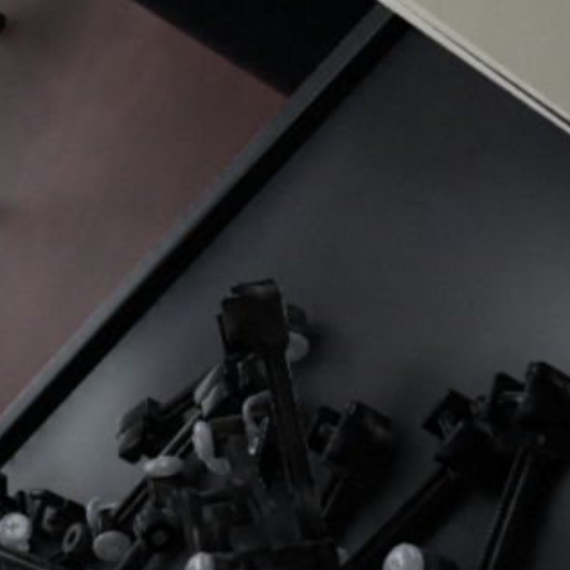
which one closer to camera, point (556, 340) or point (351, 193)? point (556, 340)
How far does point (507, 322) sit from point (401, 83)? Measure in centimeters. 7.8 centimeters
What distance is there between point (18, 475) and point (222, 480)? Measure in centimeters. 9.0 centimeters
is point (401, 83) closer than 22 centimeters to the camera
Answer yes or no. no
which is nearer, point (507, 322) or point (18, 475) point (507, 322)
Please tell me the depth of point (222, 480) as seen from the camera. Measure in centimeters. 30.9 centimeters
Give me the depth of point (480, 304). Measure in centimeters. 27.0 centimeters
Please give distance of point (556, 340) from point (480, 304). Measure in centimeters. 2.2 centimeters
